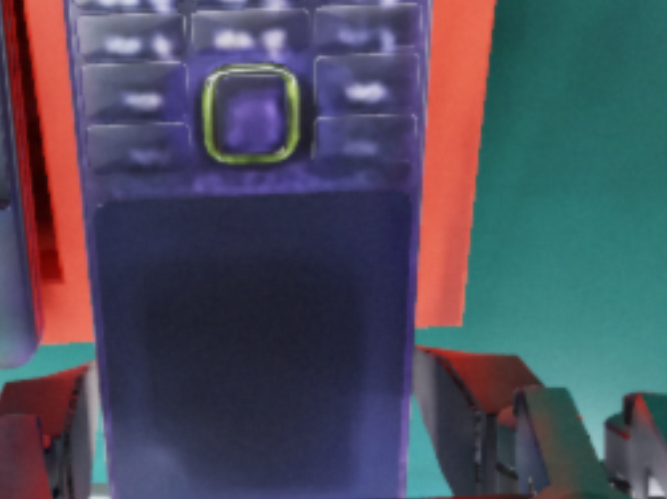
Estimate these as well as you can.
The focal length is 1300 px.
Which is the more faraway one, the spot at pixel (182, 402) or the spot at pixel (402, 14)? Tell me briefly.
Looks like the spot at pixel (182, 402).
Looking at this photo, what's the depth of the phone at (269, 168)? [centimeters] Answer in a sentence.
I'd say 20.0 cm.
closer one? the spot at pixel (54, 96) / the spot at pixel (139, 290)
Answer in a sentence.
The spot at pixel (139, 290) sits closer.
what depth is the spot at pixel (264, 102) at
[centimeters] Tell me briefly.
Looks like 19.4 cm.
How far does the camera sit from the spot at pixel (290, 341)? [centimeters] Tell me briefly.
About 21.8 cm from the camera.
How far away does the spot at pixel (227, 110) sit from the point where this was shot? [centimeters] Answer in a sentence.
It's about 19.4 cm away.
Using depth, how far is the spot at pixel (54, 96) from the phone at (269, 168)? [centimeters] Answer in a sentence.
It comes to 7.5 cm.
Give me the direct distance from the spot at pixel (182, 402) to the spot at pixel (227, 110). [centimeters] Tell me briefly.
Roughly 5.6 cm in a straight line.
